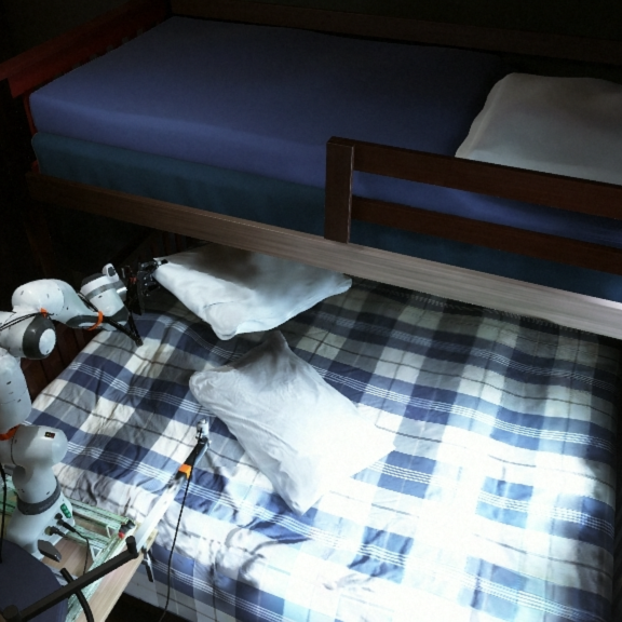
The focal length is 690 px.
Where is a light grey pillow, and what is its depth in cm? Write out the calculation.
Position in the image: (268, 407)
Edge pixels: (246, 453), (326, 383)
Size in pixels = √((326 − 246)² + (453 − 383)²) = 106 px
Physical size ≈ 36.8 cm
Distance = focal length × physical size ÷ size in pixels = 690 × 36.8 ÷ 106 = 239.5 cm
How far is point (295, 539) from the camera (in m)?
2.115
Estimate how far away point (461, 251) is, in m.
1.784
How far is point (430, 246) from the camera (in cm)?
181.2
